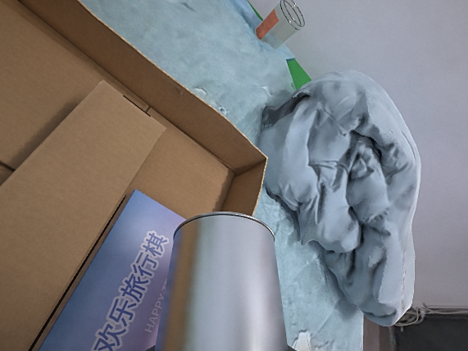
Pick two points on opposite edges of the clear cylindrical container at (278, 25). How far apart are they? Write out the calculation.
Physical span ≈ 11.7 cm
Opposite edges: (263, 41), (298, 7)
Span in the image = √((298 - 263)² + (41 - 7)²) = 49 px
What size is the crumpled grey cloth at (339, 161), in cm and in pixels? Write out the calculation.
Physical span ≈ 48.3 cm
Opposite edges: (294, 91), (414, 280)
Span in the image = √((414 - 294)² + (280 - 91)²) = 224 px
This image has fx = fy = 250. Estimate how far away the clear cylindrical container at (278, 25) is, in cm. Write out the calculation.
Depth = focal length × physical span / span in the image = 250 × 11.7 / 49 = 59.7 cm
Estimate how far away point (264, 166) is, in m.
0.36
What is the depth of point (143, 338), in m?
0.24
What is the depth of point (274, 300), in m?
0.15
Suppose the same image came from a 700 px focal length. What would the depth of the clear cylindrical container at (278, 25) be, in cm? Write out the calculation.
Depth = focal length × physical span / span in the image = 700 × 11.7 / 49 = 167.1 cm
